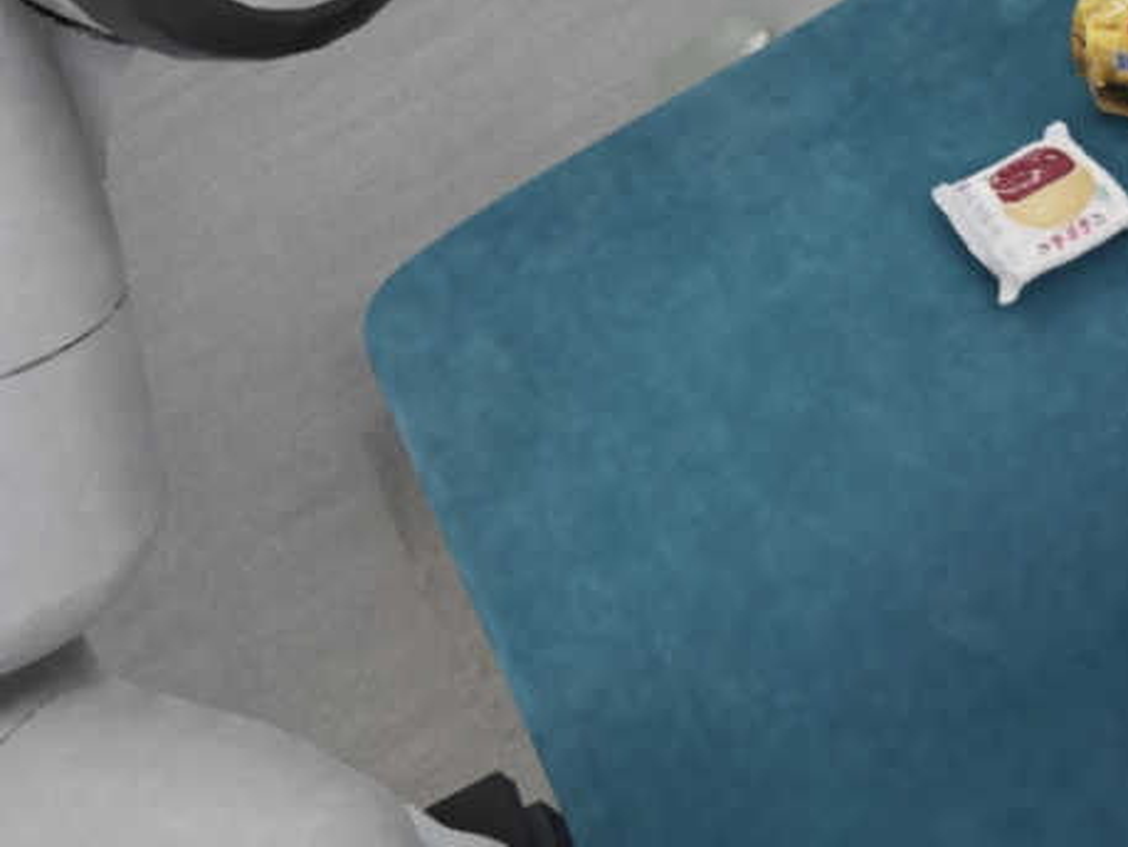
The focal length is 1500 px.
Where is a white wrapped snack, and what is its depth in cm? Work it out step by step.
Position in the image: (1035, 183)
Edges: (970, 247), (1107, 173)
Apparent span = sqrt((1107 - 970)^2 + (247 - 173)^2) = 156 px
Physical span ≈ 9.2 cm
Distance = focal length * physical span / apparent span = 1500 * 9.2 / 156 = 88.5 cm
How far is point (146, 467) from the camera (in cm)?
43.1
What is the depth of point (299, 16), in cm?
35.1
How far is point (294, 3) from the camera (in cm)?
34.8
